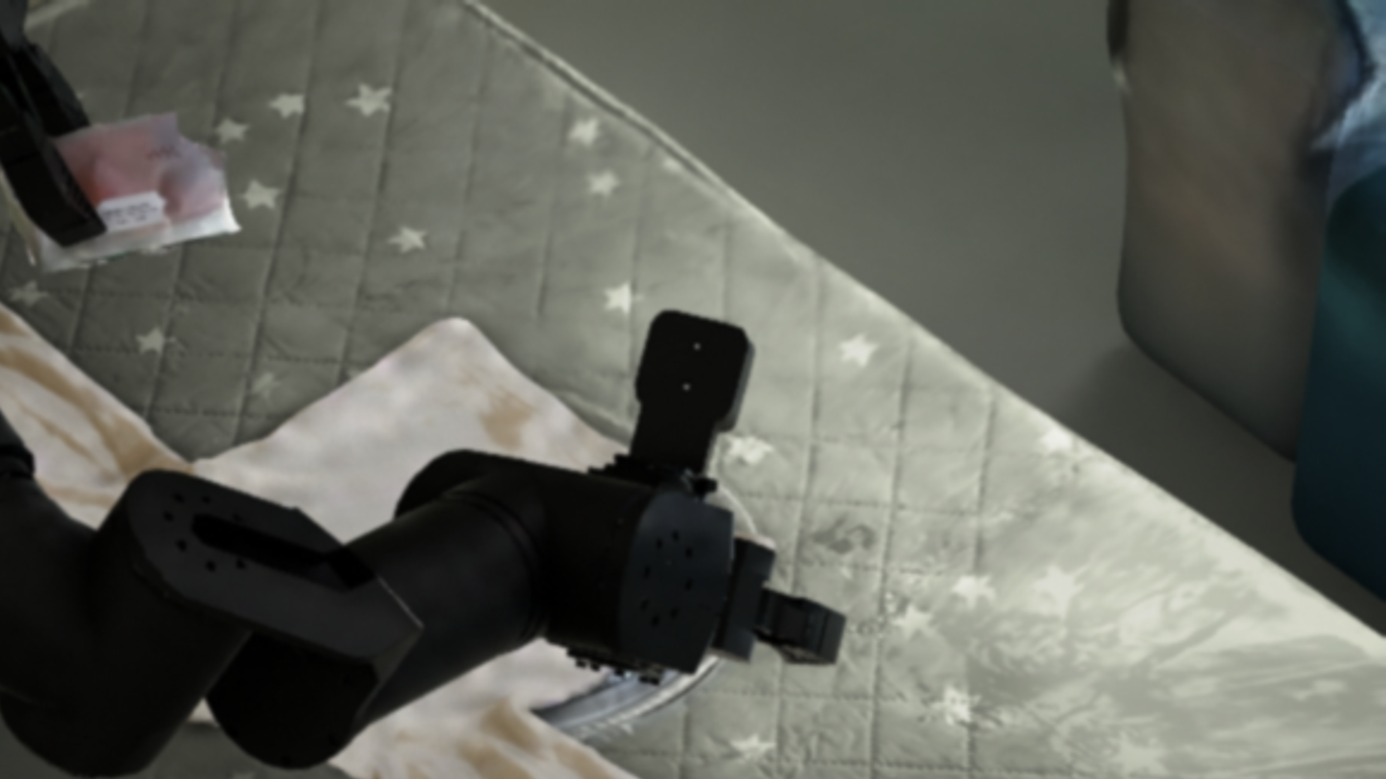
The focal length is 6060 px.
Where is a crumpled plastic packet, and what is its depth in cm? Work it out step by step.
Pixel: (139, 189)
Opposite edges: (103, 121), (130, 255)
Span in the image = √((130 − 103)² + (255 − 121)²) = 137 px
Real span ≈ 7.6 cm
Depth = focal length × real span / span in the image = 6060 × 7.6 / 137 = 336.2 cm
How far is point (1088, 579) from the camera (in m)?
3.31
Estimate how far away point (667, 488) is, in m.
2.77
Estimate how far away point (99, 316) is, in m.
3.47
